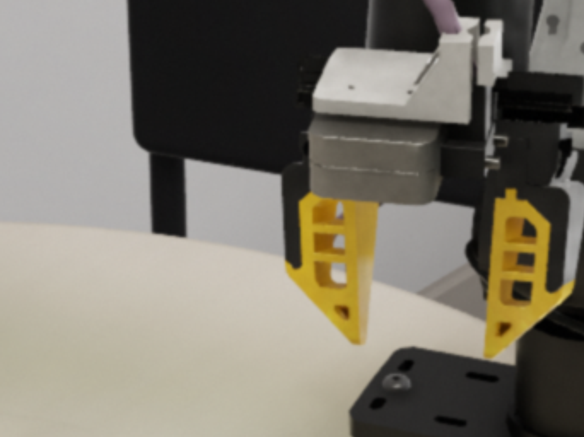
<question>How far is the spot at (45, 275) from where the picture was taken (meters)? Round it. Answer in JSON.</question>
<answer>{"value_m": 1.7}</answer>
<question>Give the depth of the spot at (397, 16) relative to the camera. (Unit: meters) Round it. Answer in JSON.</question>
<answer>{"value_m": 1.2}</answer>
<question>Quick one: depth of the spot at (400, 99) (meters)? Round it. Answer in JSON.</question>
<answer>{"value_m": 1.1}</answer>
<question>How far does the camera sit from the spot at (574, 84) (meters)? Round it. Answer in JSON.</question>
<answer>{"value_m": 1.2}</answer>
